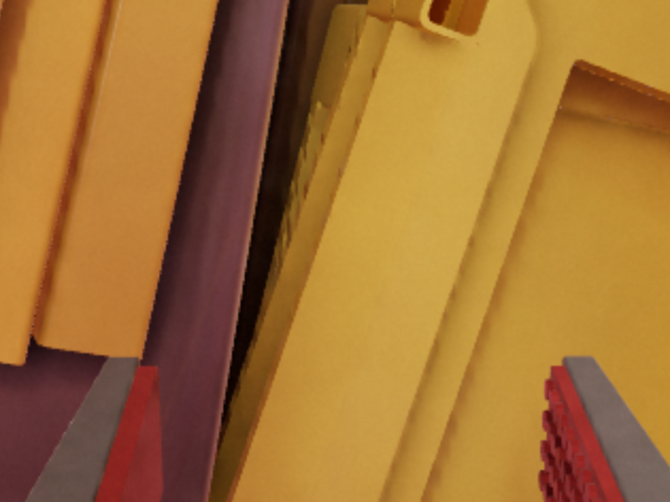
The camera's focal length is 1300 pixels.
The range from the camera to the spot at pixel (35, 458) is 0.42 m.
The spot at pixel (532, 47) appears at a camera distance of 0.42 m.
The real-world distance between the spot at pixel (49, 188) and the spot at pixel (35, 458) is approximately 0.09 m.
